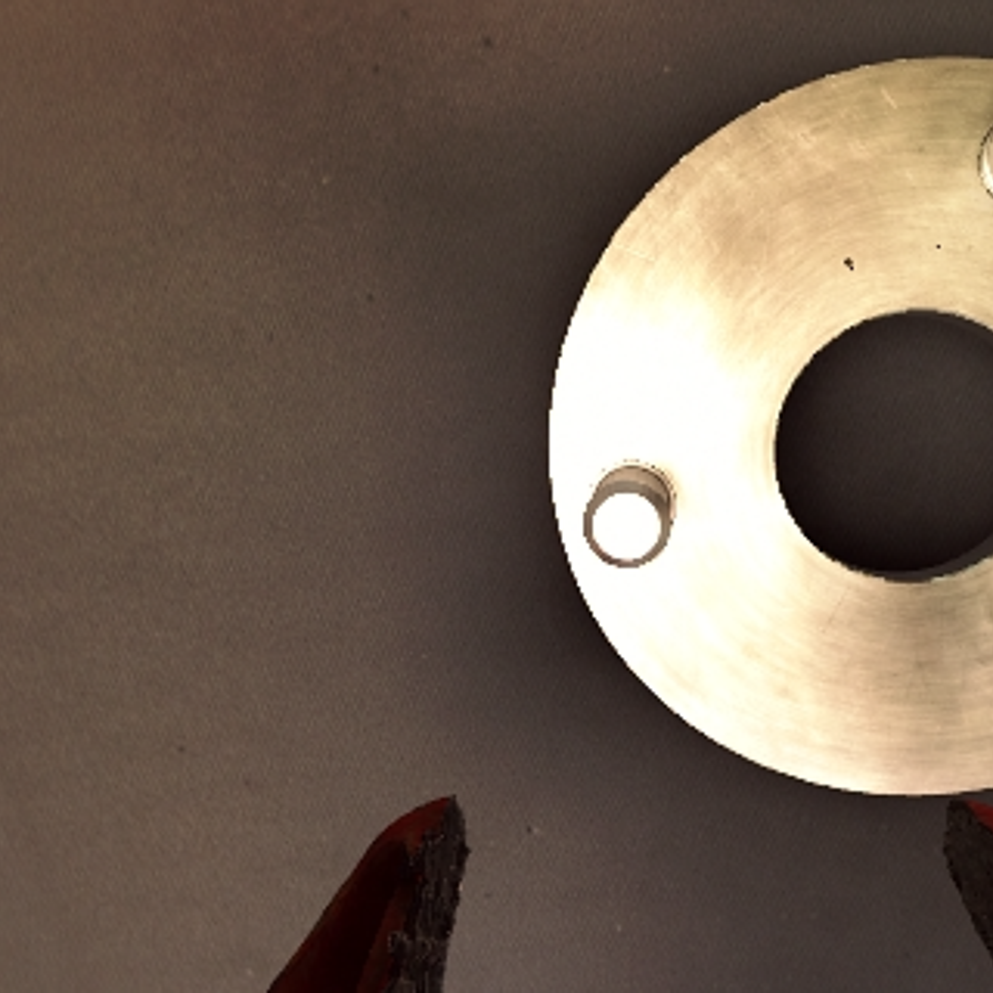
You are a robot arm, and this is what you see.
the silver carrier plate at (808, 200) offset from the gripper tips along pointing direction = 0.06 m
Tool tip up/down in camera frame to the silver carrier plate = up
the spot at (131, 721) from gripper fingertips = 0.14 m
left or right from the gripper to the silver carrier plate = right
